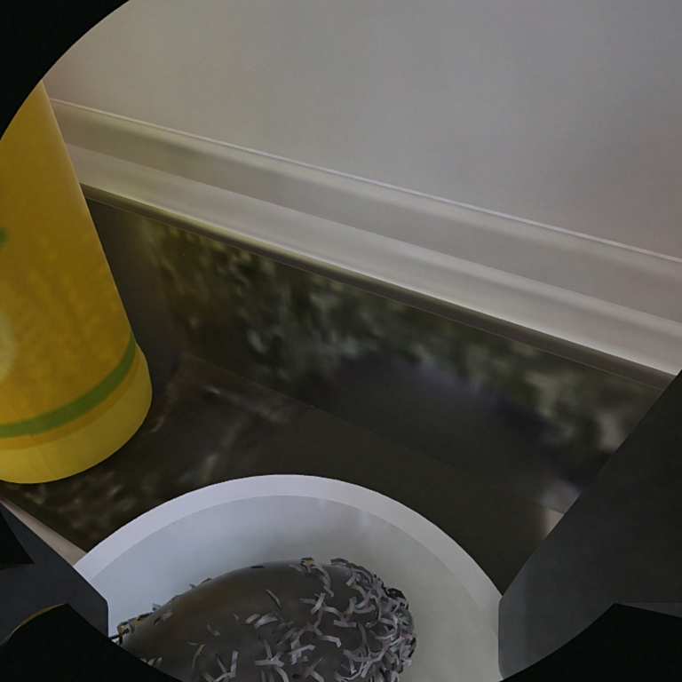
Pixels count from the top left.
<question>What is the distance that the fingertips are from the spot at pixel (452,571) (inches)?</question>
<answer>Measured from the fingertips, the spot at pixel (452,571) is 1.3 inches away.</answer>
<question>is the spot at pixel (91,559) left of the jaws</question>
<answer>yes</answer>
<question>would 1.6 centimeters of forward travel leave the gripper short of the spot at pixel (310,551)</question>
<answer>yes</answer>
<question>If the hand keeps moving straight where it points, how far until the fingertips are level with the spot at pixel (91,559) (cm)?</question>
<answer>The forward distance from the fingertips along the tool axis to the spot at pixel (91,559) is 1.6 centimeters.</answer>
